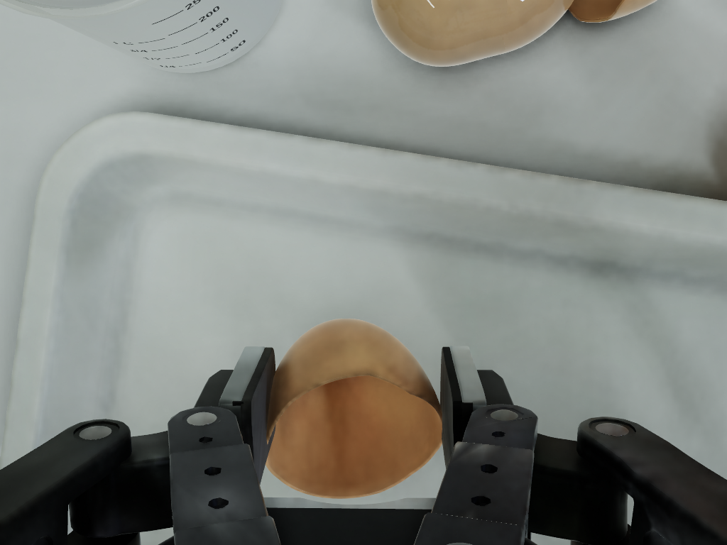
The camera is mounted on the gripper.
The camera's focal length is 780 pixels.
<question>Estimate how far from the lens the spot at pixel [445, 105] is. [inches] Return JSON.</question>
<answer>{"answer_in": 10.2}</answer>
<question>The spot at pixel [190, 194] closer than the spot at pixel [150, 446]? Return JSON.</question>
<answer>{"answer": false}</answer>
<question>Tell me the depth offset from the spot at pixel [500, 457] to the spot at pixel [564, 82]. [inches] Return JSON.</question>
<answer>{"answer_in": 5.3}</answer>
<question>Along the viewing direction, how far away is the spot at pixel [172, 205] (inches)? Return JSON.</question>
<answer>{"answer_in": 10.3}</answer>
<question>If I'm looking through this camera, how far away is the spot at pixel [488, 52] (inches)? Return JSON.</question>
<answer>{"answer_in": 9.2}</answer>
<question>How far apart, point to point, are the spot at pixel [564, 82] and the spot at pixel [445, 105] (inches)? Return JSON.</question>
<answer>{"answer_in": 1.5}</answer>
